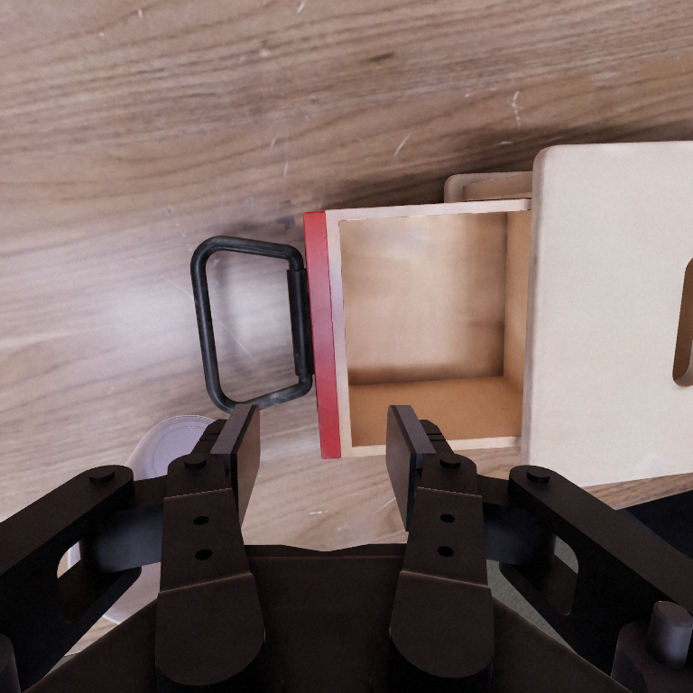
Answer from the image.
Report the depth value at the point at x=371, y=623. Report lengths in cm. 6.8 centimeters
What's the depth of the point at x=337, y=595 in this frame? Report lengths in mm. 72 millimeters
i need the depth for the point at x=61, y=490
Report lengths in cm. 9.7 centimeters
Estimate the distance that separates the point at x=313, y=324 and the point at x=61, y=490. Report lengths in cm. 12.7 centimeters
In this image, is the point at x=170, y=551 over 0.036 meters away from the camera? Yes
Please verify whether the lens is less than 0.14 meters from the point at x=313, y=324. No
